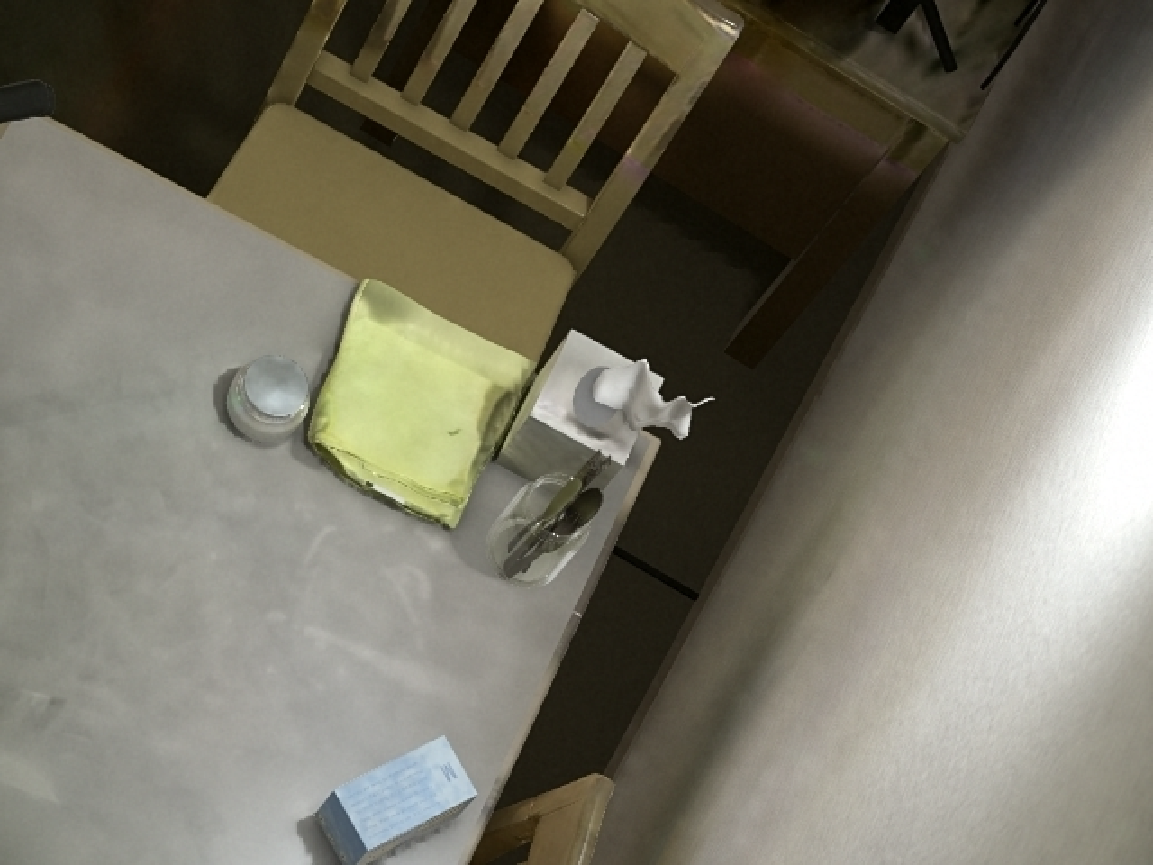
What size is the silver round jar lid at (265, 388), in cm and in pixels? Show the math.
Real size ≈ 6.7 cm
Opposite edges: (241, 388), (308, 388)
Apparent size = 308 − 241 = 67 px
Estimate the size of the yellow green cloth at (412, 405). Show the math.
Real size ≈ 18.6 cm
Opposite edges: (332, 365), (497, 448)
Apparent size = √((497 − 332)² + (448 − 365)²) = 185 px
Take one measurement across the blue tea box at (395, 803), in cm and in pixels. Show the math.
Real size ≈ 14.8 cm
Opposite edges: (327, 837), (464, 769)
Apparent size = √((464 − 327)² + (837 − 769)²) = 153 px
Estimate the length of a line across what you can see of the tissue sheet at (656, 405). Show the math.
Real size ≈ 10.3 cm
Opposite edges: (601, 372), (689, 425)
Apparent size = √((689 − 601)² + (425 − 372)²) = 103 px
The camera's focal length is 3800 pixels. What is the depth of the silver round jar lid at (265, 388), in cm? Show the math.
Distance from the camera = focal length × real size / apparent size = 3800 × 6.7 / 67 = 380.0 cm
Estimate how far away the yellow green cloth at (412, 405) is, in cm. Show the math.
Distance from the camera = focal length × real size / apparent size = 3800 × 18.6 / 185 = 382.1 cm
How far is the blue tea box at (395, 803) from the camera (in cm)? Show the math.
Distance from the camera = focal length × real size / apparent size = 3800 × 14.8 / 153 = 367.6 cm
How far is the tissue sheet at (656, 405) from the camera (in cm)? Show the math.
Distance from the camera = focal length × real size / apparent size = 3800 × 10.3 / 103 = 380.0 cm
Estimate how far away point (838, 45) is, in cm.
426.2
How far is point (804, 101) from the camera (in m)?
4.412
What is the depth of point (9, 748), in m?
3.626
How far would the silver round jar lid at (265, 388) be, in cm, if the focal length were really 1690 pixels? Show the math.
Distance from the camera = focal length × real size / apparent size = 1690 × 6.7 / 67 = 169.0 cm
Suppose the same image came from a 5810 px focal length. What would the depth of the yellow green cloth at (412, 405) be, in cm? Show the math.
Distance from the camera = focal length × real size / apparent size = 5810 × 18.6 / 185 = 584.1 cm
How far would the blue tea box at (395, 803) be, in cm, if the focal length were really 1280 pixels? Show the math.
Distance from the camera = focal length × real size / apparent size = 1280 × 14.8 / 153 = 123.8 cm
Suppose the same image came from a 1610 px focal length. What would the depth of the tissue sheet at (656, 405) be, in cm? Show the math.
Distance from the camera = focal length × real size / apparent size = 1610 × 10.3 / 103 = 161.0 cm
